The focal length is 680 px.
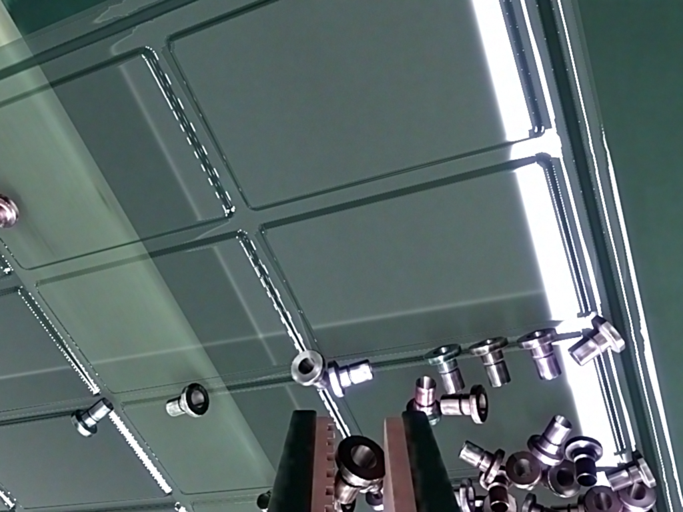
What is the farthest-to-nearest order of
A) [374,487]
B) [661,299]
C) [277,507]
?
[374,487]
[661,299]
[277,507]

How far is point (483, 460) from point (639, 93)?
0.100m

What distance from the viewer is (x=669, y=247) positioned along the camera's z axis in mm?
144

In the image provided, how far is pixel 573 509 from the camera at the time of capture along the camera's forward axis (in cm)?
18.2

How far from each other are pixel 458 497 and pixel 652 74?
118mm

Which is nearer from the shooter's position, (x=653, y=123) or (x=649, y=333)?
(x=653, y=123)

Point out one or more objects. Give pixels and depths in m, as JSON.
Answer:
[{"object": "flanged metal fitting", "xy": [356, 460], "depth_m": 0.121}]

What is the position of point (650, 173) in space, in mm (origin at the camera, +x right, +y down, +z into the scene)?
(62, -16, 136)

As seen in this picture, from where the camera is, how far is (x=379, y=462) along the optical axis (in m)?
0.117

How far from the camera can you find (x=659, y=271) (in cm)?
14.8

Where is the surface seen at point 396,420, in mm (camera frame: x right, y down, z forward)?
(9, 28, 116)

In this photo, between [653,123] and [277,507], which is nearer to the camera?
[277,507]

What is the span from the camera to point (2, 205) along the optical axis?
0.554 feet

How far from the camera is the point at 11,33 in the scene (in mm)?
148

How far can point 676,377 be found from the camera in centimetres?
16.2

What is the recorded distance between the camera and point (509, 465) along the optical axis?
0.179 metres

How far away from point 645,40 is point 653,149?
0.072 ft

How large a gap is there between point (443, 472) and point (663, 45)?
0.278 ft
